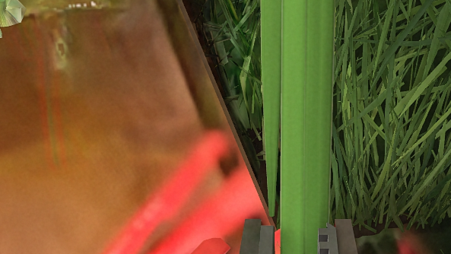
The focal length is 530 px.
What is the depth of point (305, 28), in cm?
11.0
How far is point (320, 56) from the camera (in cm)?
11.1
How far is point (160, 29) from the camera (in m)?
0.26
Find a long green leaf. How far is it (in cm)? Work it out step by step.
Location: (300, 55)
Edges: (262, 95), (333, 97)
Apparent size = sqrt((333 - 262)^2 + (97 - 95)^2) = 71 px
Real size ≈ 1.5 cm
Distance = focal length * real size / apparent size = 530 * 1.5 / 71 = 11.2 cm
